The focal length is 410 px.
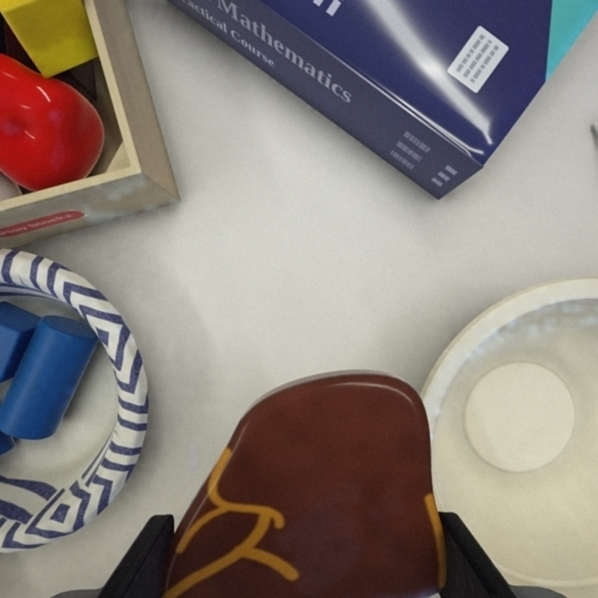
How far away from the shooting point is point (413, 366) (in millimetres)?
233

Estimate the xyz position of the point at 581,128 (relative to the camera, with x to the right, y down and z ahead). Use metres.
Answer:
(0.160, -0.097, 0.230)

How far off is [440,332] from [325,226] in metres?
0.089

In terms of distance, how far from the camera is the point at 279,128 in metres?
0.228

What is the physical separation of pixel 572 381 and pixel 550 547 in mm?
88

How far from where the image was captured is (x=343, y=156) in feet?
0.751

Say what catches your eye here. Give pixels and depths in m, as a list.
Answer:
- blue cylindrical block [49,355]: 0.199 m

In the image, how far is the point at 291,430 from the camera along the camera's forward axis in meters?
0.106

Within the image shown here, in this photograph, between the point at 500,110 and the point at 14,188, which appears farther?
the point at 14,188

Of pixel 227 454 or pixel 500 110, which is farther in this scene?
pixel 500 110

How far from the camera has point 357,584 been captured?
107mm

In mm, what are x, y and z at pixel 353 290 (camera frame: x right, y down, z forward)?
(31, -5, 231)

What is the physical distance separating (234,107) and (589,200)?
208 mm

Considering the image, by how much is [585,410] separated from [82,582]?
12.07 inches

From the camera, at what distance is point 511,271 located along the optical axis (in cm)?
23.2

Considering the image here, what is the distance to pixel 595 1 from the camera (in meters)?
0.181

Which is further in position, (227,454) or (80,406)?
(80,406)

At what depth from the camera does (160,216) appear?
0.229 meters
